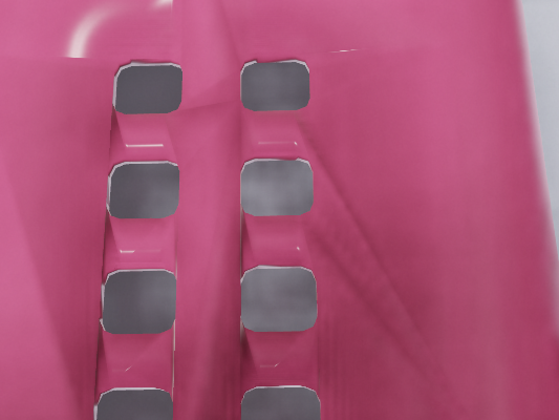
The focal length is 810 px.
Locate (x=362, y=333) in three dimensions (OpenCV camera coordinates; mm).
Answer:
(8, 12, 79)

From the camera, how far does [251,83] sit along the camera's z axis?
5.56 inches

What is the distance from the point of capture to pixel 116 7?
0.301 ft

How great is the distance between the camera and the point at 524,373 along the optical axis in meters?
0.077

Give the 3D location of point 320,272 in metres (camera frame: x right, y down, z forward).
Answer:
(0.004, 0.006, 0.081)

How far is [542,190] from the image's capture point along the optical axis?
0.088 metres

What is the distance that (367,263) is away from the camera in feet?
0.266

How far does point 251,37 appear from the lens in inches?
3.55

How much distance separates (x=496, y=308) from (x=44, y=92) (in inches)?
2.08

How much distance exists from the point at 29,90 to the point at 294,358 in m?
0.041

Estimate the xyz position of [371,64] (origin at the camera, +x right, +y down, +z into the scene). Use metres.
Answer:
(0.010, -0.016, 0.089)

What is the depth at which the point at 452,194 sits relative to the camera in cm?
8.3

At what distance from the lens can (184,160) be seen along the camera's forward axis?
0.279 ft

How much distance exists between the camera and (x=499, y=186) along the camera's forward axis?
8.4 cm

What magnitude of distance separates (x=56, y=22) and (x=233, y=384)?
0.150ft

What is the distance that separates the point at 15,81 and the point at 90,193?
16 mm

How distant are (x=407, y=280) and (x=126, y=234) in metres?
0.029
